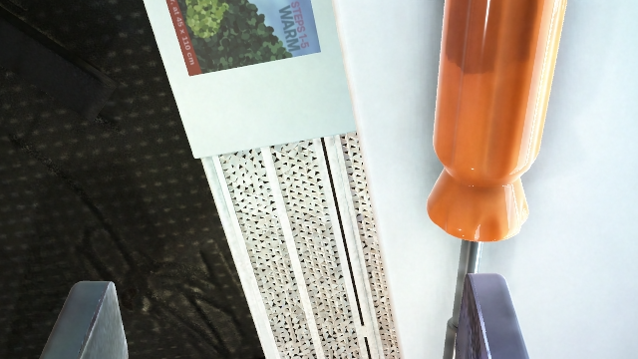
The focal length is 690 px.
The 3D distance between point column 217, row 217 and point column 251, row 9 comes to 82 cm.
The camera is separated from point column 395, row 303 by 25 cm.
From the lens, point column 251, row 9 is about 37 cm away.
